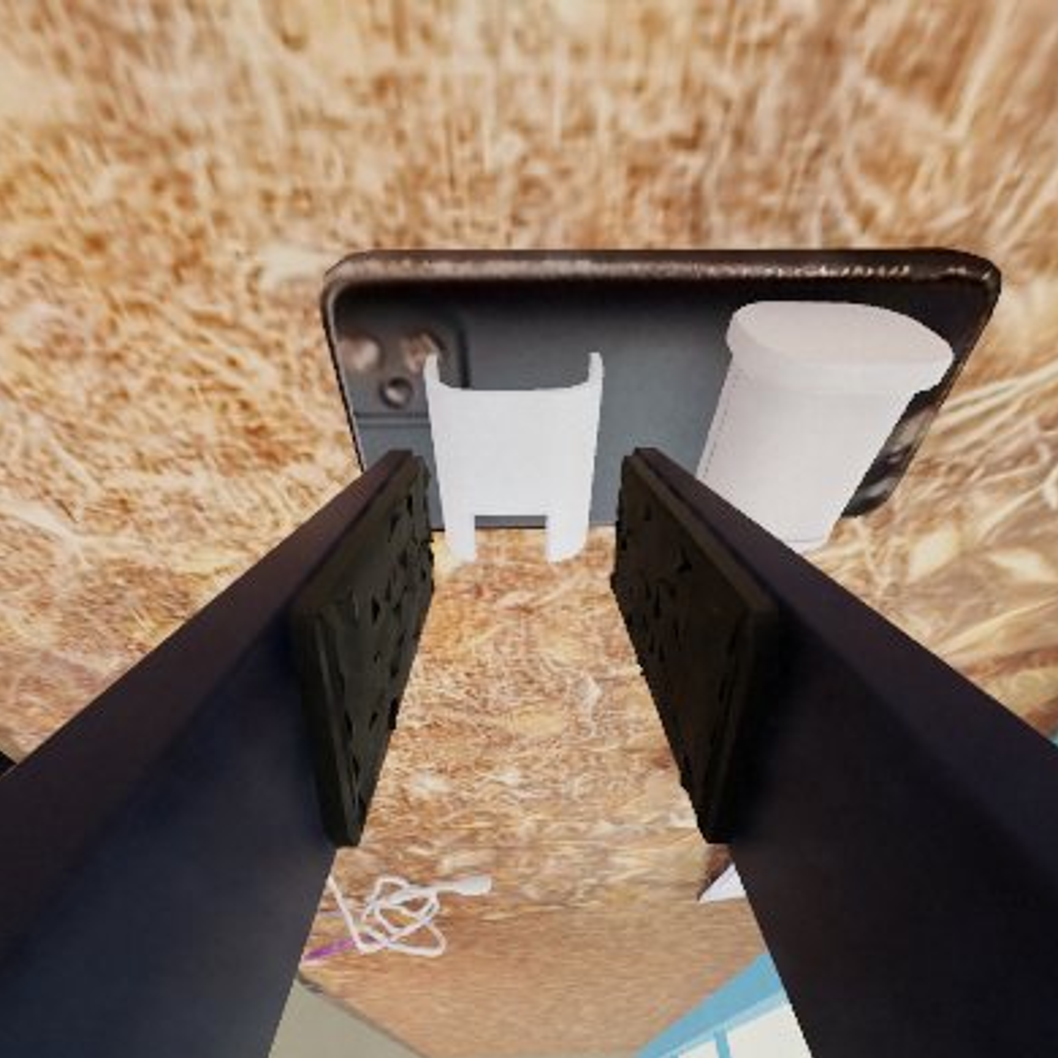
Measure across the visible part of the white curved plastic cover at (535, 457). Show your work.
Real span ≈ 4.0 cm
Edges: (436, 459), (593, 456)
Span in pixels = √((593 - 436)² + (459 - 456)²) = 157 px
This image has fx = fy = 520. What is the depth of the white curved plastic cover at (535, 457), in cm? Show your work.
Depth = focal length × real span / span in pixels = 520 × 4.0 / 157 = 13.2 cm
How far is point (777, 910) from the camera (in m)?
0.039
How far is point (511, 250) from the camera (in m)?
0.126
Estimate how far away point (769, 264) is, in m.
0.122
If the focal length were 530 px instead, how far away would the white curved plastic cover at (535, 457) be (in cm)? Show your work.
Depth = focal length × real span / span in pixels = 530 × 4.0 / 157 = 13.5 cm
